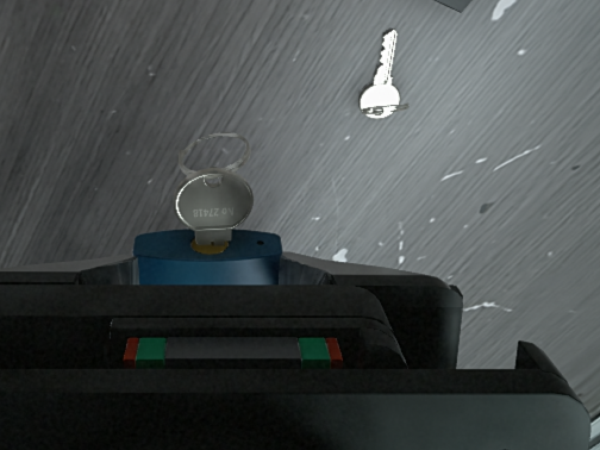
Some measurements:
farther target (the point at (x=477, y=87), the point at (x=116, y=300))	the point at (x=477, y=87)
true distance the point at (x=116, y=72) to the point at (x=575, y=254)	0.23 metres
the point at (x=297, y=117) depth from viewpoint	0.31 metres
